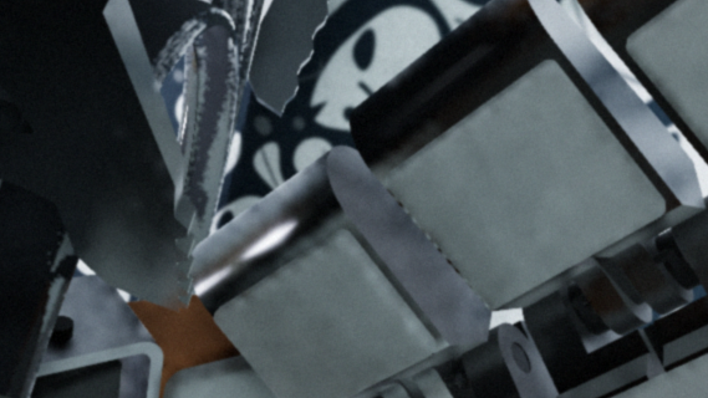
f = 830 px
| depth to the surface at column 431, row 69 | 10.3 cm. |
| the surface at column 478, row 30 depth (from camera) | 9.9 cm. |
| sensor-to-surface at column 652, row 336 distance | 11.2 cm. |
| the surface at column 232, row 10 camera range | 21.9 cm. |
| the surface at column 270, row 378 range from camera | 12.0 cm. |
